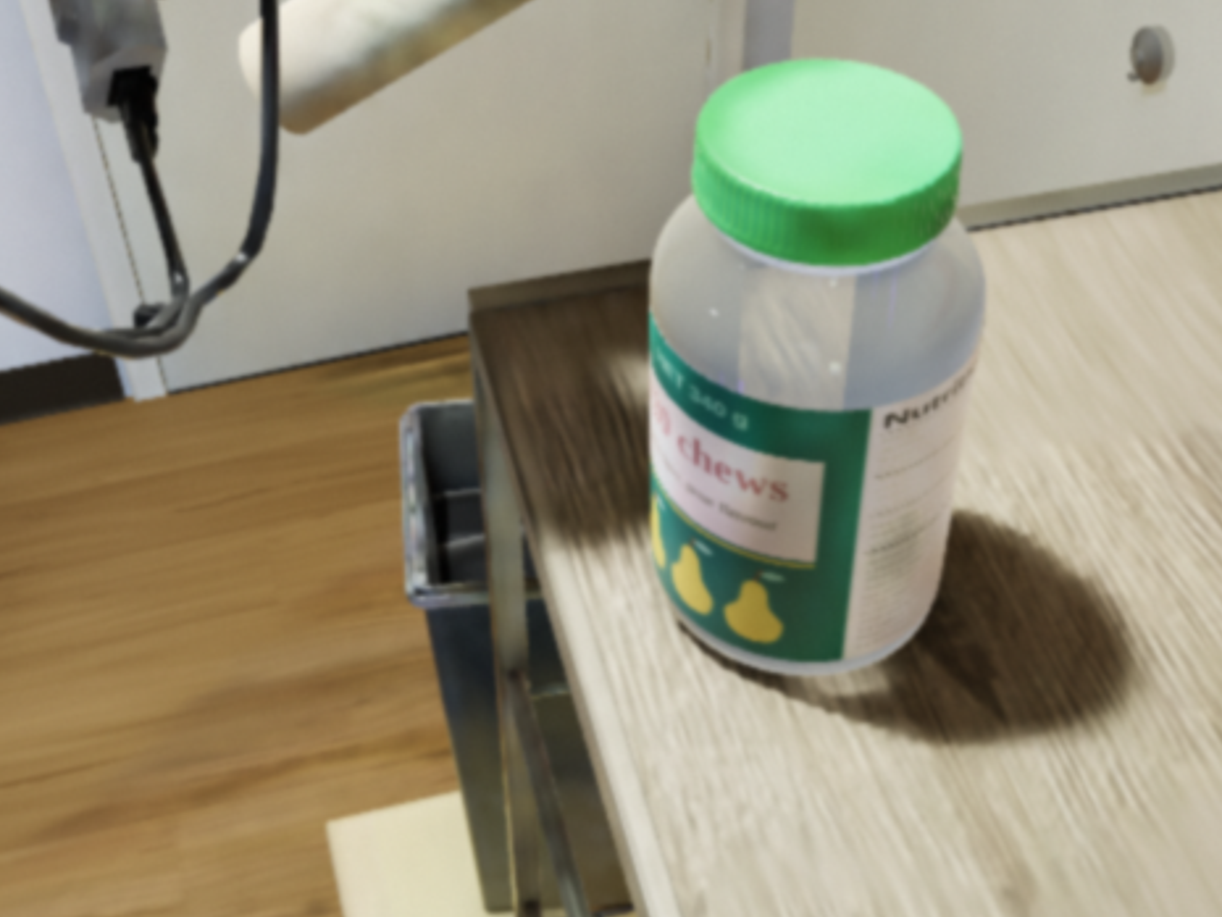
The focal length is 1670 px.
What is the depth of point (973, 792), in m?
0.445
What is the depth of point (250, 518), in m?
2.439
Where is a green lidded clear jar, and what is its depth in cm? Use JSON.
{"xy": [771, 356], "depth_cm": 39.2}
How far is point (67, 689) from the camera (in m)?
2.246
